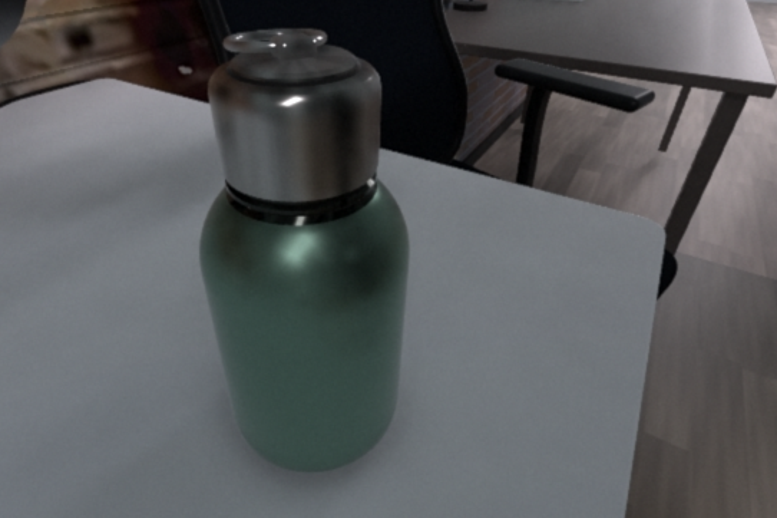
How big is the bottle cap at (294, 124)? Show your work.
Actual span ≈ 4.4 cm
Opposite edges: (294, 28), (294, 202)
Span in the image = 202 - 28 = 174 px
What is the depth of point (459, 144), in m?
0.957
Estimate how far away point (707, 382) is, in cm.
114.1
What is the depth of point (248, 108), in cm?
10.7
